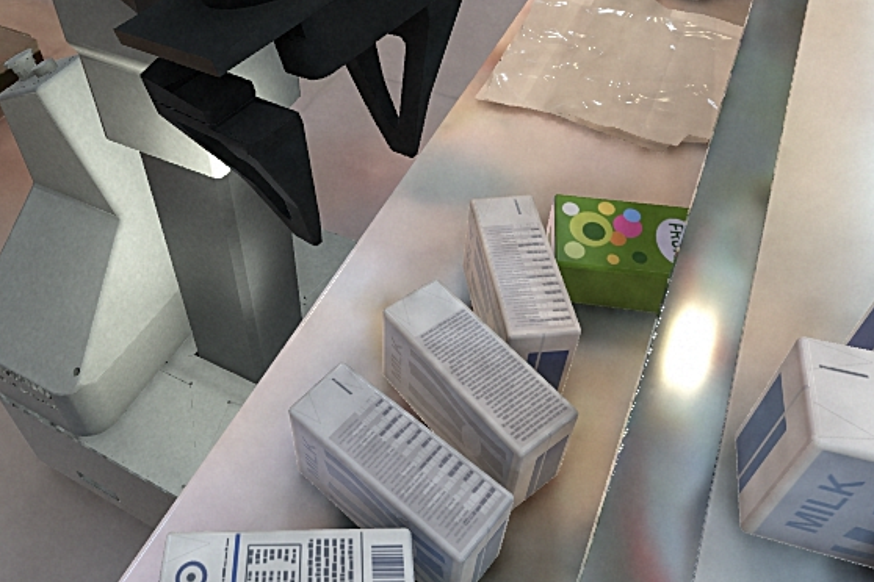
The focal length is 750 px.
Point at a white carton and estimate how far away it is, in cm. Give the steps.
Location: (397, 465)
Edge pixels: (307, 391), (491, 562)
Apparent size = sqrt((491 - 307)**2 + (562 - 391)**2) = 251 px
True size ~ 11.5 cm
Distance from the camera = focal length * true size / apparent size = 750 * 11.5 / 251 = 34.4 cm
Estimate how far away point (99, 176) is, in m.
0.954
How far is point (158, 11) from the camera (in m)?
0.257
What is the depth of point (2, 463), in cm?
125.8
